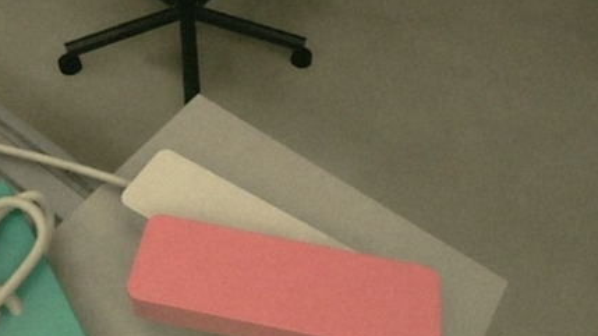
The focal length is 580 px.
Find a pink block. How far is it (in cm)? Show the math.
Position in the image: (239, 275)
Edges: (133, 263), (440, 324)
Size in the image = sqrt((440 - 133)^2 + (324 - 263)^2) = 313 px
Actual size ≈ 16.2 cm
Depth = focal length * actual size / size in the image = 580 * 16.2 / 313 = 30.0 cm
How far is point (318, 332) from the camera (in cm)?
29.2
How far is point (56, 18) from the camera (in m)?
1.583
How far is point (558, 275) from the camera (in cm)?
123.4
